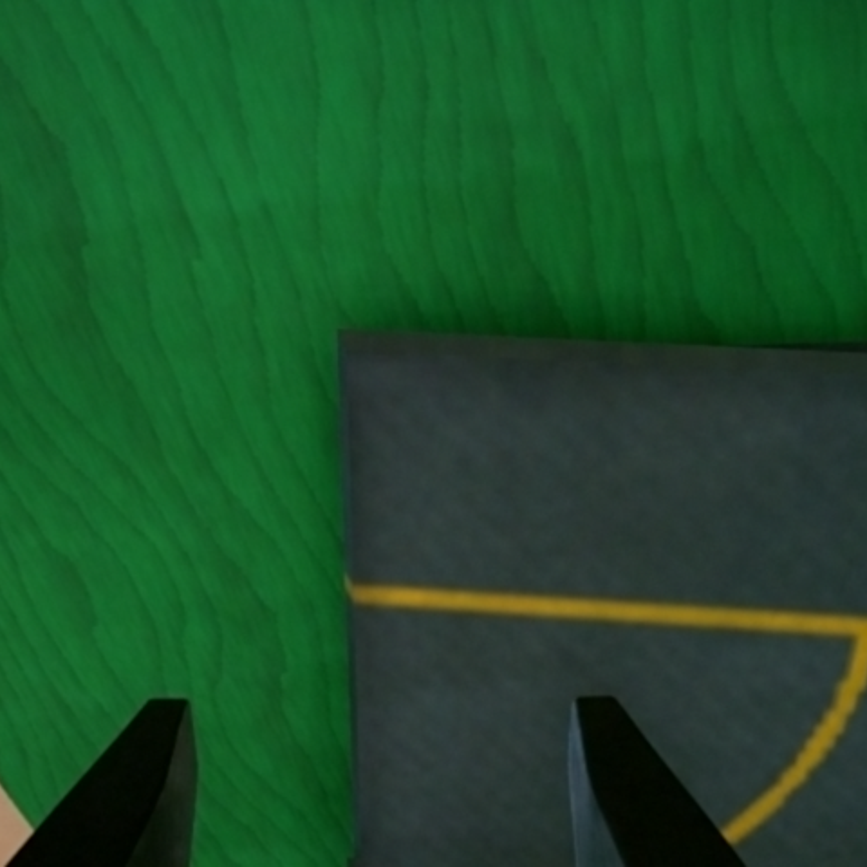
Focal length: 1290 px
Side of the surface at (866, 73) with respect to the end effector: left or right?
right

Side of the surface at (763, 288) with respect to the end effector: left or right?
right

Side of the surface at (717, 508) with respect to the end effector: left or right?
right

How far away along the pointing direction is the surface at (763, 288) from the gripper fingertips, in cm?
about 2.0 cm

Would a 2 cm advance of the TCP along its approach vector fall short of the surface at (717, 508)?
no

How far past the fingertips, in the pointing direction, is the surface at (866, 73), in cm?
about 1.7 cm

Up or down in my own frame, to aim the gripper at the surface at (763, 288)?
up

